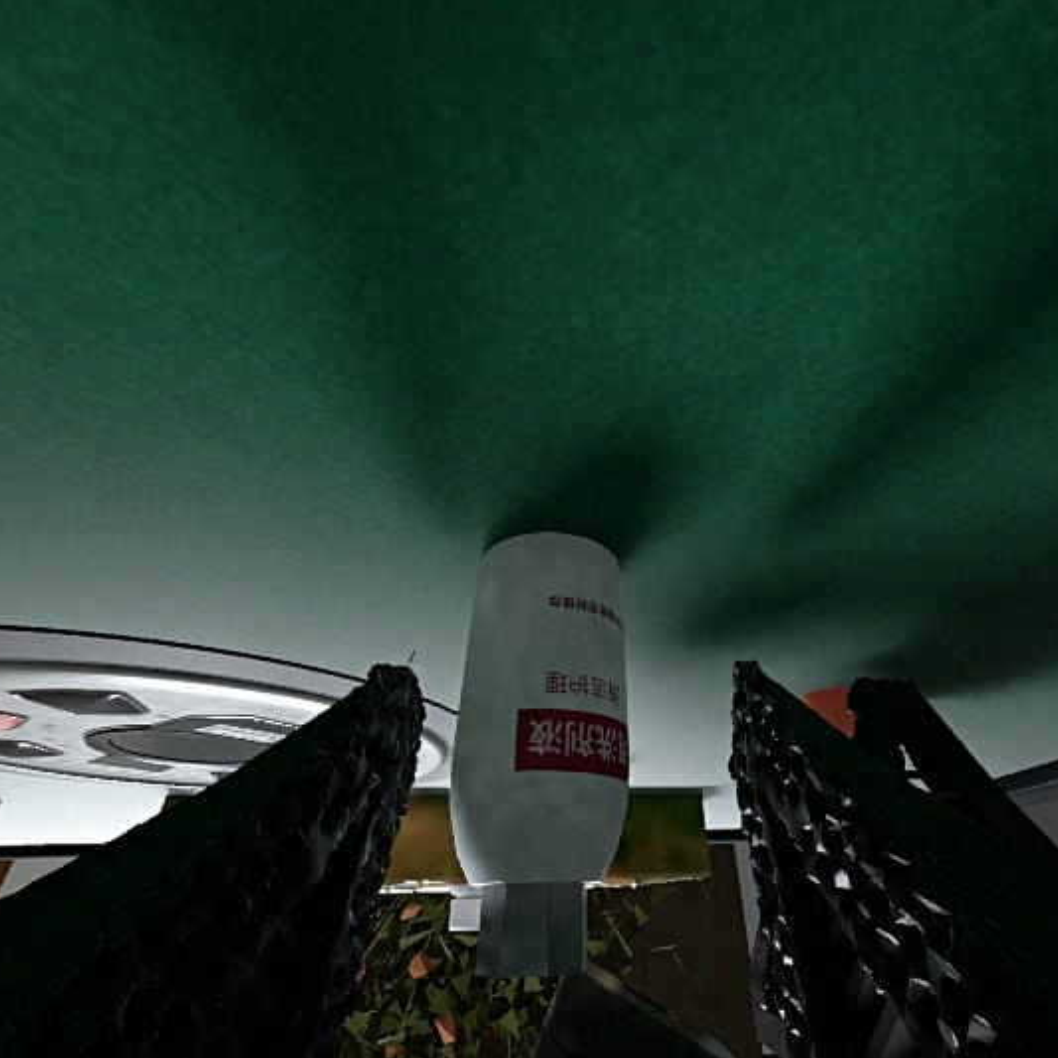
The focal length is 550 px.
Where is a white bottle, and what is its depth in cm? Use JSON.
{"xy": [558, 834], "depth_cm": 6.9}
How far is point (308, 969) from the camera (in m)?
0.065
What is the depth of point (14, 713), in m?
0.172
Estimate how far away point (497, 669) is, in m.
0.081
